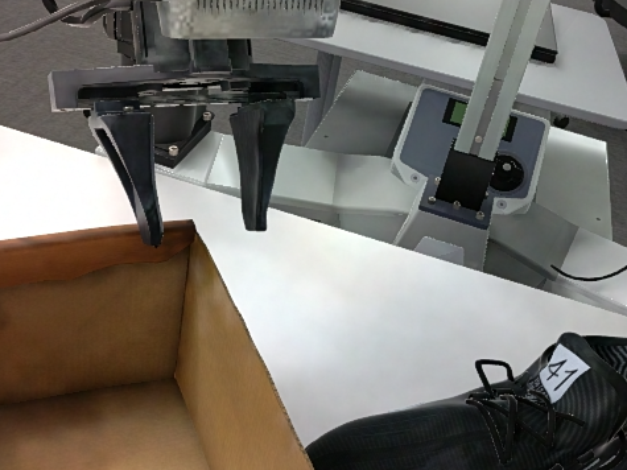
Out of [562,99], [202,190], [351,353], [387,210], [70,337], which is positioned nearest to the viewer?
[70,337]

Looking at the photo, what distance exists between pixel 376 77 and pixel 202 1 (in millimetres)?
874

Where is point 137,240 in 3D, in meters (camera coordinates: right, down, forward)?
(-0.098, 0.003, 0.427)

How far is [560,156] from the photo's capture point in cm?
107.0

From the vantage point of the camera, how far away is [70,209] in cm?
64.8

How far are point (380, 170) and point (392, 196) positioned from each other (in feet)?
0.178

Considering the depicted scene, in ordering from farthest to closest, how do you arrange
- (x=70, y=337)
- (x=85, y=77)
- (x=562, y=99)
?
(x=562, y=99)
(x=70, y=337)
(x=85, y=77)

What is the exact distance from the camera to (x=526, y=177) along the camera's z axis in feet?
2.767

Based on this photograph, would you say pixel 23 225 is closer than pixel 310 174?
Yes

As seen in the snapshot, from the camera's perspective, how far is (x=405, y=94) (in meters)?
1.146

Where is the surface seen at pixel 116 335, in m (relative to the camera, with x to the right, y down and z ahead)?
(-0.122, 0.062, 0.473)

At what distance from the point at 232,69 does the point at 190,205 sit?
1.003 feet

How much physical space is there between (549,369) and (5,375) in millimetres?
324

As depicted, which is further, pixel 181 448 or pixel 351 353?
pixel 351 353

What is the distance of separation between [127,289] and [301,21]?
19.7 cm

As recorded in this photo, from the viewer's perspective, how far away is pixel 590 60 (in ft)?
3.322

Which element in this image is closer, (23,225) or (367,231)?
(23,225)

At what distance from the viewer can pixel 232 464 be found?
16.49 inches

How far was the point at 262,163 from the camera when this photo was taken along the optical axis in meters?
0.414

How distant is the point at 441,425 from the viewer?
442 mm

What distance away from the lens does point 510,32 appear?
646 millimetres

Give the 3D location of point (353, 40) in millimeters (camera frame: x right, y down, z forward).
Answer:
(48, -237, 912)

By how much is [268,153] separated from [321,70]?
0.757 meters
